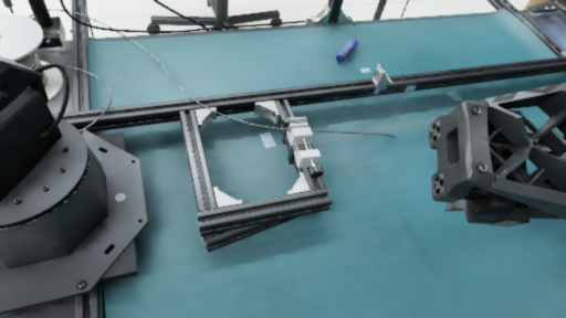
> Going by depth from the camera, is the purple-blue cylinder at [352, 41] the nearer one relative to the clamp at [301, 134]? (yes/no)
No
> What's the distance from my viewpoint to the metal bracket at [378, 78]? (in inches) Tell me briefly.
Maybe 22.4 inches.
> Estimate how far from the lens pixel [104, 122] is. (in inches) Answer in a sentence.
It's about 18.6 inches away.
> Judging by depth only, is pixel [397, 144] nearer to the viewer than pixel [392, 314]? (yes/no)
No
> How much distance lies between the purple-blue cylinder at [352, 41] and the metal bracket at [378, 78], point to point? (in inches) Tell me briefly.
Straight line: 5.5 inches.
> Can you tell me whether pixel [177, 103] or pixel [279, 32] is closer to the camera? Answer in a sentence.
It looks like pixel [177, 103] is nearer.
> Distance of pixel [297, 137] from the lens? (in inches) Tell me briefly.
Somewhere near 18.4 inches.
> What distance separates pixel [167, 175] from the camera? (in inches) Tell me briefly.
Estimated at 18.8 inches.
